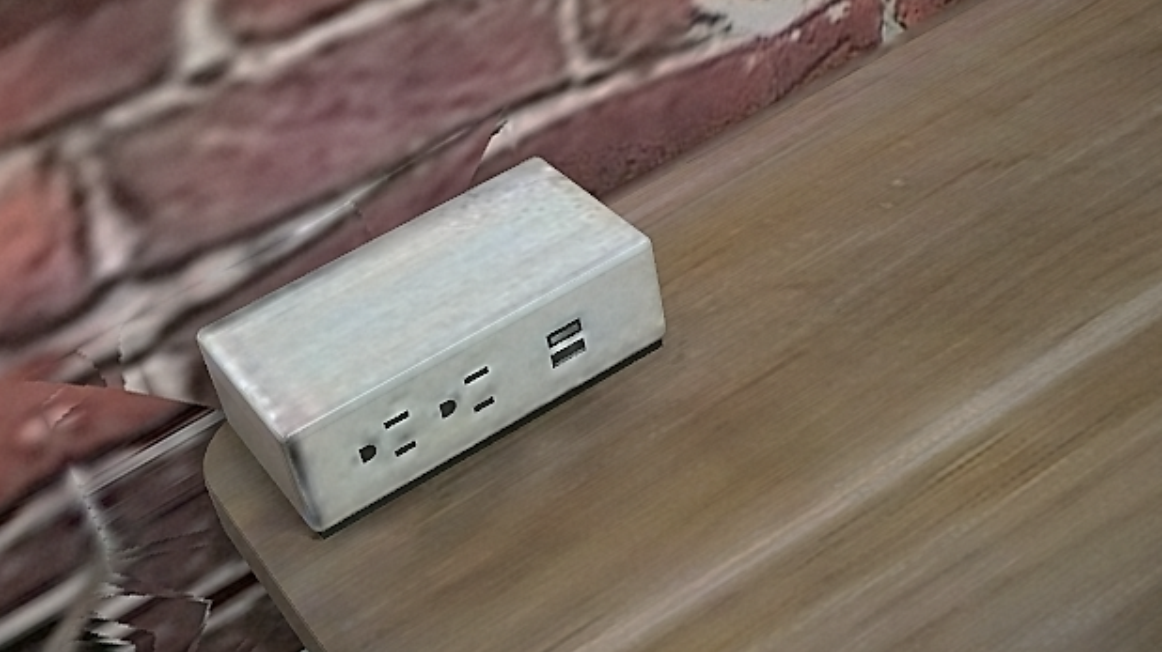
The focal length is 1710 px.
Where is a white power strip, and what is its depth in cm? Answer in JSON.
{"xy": [440, 316], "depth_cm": 55.1}
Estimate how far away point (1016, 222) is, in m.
0.604
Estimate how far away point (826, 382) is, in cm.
56.1
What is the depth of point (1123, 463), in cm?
51.1
